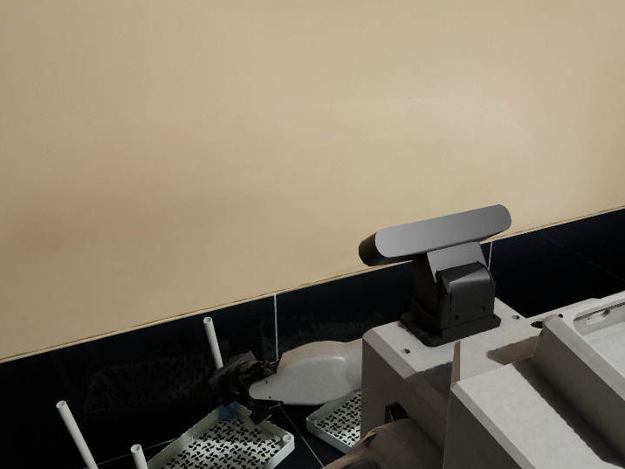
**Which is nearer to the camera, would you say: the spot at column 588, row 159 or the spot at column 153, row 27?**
The spot at column 153, row 27.

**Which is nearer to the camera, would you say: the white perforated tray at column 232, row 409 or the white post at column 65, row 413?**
The white post.

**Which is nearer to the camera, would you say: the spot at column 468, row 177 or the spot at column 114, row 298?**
The spot at column 114, row 298.

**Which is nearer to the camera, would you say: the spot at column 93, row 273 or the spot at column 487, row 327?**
The spot at column 487, row 327.

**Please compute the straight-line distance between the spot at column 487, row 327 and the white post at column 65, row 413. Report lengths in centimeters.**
80 centimeters.

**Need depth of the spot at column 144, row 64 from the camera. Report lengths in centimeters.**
124 centimeters.

